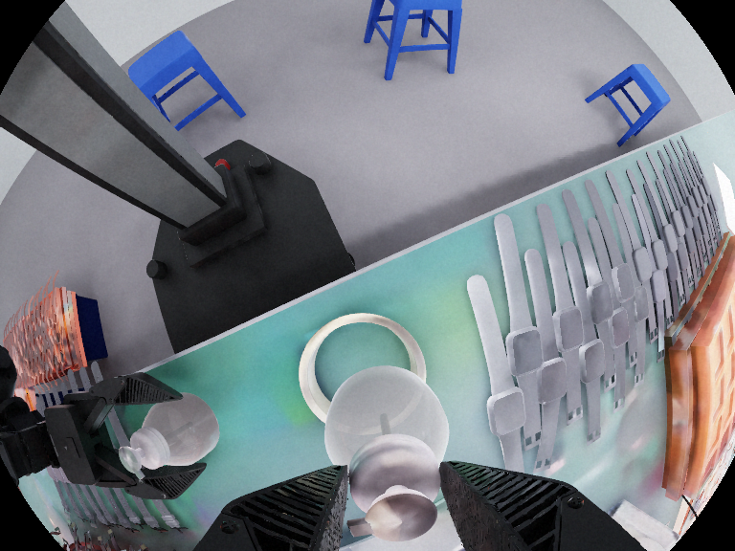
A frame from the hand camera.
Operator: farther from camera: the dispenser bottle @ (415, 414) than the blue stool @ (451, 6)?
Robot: No.
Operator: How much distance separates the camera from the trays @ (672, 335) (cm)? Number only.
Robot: 22.1
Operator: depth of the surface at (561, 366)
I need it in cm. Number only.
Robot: 22.5
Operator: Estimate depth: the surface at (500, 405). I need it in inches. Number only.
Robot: 8.7
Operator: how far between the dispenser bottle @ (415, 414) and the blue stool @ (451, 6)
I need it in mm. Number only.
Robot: 1356
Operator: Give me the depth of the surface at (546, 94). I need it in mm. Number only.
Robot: 1153
